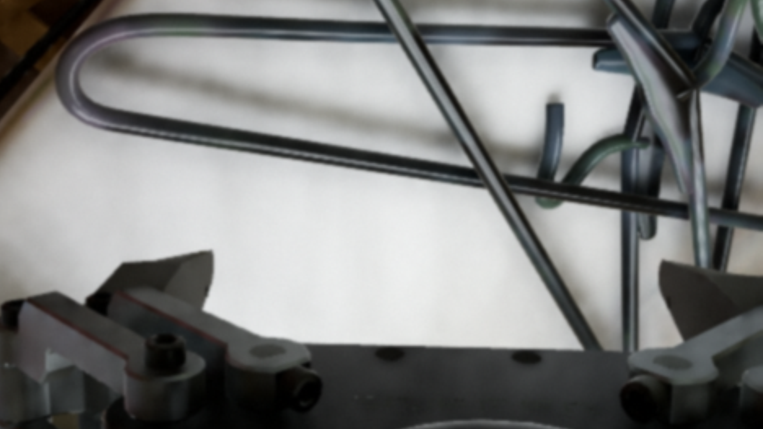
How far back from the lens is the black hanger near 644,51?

13.2 inches

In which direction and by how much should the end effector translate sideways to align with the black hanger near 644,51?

right: 3.2 inches

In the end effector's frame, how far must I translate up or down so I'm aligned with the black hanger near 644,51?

up: 1.7 inches

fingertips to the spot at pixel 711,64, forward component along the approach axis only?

5.1 inches

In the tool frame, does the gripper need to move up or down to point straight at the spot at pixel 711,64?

up

